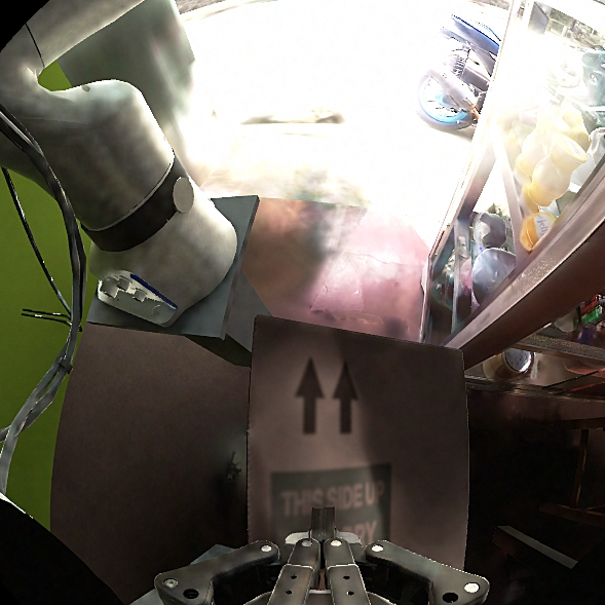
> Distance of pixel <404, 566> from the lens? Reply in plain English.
Maybe 0.076 m.
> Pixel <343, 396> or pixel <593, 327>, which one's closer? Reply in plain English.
I'd say pixel <343, 396>.
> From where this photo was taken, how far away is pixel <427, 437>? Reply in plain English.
About 0.198 m.
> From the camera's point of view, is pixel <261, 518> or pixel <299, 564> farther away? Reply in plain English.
Looks like pixel <261, 518>.
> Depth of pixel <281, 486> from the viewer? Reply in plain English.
I'd estimate 0.146 m.
